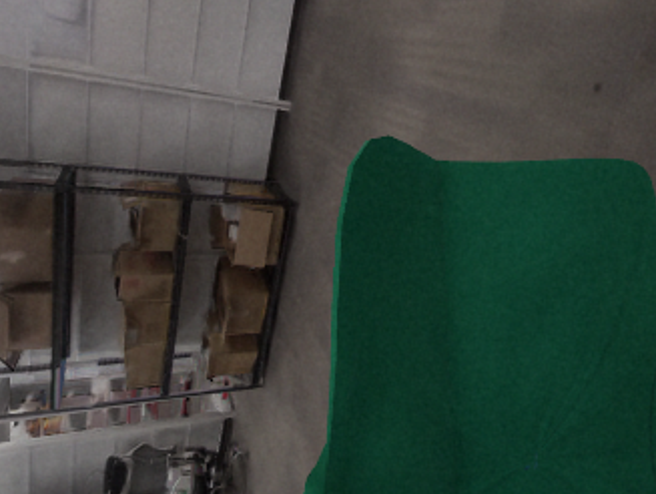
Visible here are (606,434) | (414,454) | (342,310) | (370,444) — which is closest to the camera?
(342,310)

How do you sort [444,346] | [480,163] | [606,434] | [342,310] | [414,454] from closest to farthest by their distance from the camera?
[342,310] → [414,454] → [444,346] → [480,163] → [606,434]

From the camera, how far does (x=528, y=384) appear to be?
0.240 meters

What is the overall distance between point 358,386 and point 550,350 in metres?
0.159

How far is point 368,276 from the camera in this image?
0.142 metres

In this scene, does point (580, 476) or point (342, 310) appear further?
point (580, 476)

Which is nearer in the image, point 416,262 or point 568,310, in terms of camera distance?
point 416,262

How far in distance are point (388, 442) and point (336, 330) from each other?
57mm

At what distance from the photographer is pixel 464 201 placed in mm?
229

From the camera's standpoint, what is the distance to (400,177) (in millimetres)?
171

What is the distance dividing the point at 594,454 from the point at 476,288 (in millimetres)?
123

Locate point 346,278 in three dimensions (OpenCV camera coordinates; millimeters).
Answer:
(6, 9, 129)

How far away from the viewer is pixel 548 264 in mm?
252

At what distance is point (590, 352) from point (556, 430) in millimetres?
51

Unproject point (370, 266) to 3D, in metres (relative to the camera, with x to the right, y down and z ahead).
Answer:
(0.014, 0.006, 0.144)

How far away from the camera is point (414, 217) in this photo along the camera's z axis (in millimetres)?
183

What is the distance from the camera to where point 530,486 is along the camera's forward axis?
0.776 ft

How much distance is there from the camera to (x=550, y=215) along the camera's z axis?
25.5 cm

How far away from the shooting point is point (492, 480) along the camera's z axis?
0.227 meters

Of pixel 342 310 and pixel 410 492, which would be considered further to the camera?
pixel 410 492

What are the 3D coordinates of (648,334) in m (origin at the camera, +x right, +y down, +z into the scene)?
(0.215, 0.057, 0.295)

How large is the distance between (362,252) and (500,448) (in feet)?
0.508

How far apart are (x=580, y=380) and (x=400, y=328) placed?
0.157 m
